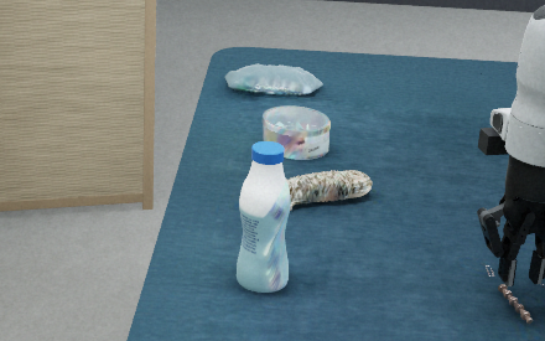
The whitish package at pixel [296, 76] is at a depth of 1.97 m.
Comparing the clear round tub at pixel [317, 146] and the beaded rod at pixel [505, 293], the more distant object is the clear round tub.
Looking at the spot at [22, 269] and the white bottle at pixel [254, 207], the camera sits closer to the white bottle at pixel [254, 207].
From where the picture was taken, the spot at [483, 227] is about 1.29 m away.
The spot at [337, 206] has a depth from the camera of 1.57 m.
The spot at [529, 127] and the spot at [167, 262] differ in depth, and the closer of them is the spot at [529, 127].
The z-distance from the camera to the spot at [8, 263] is 2.81 m.
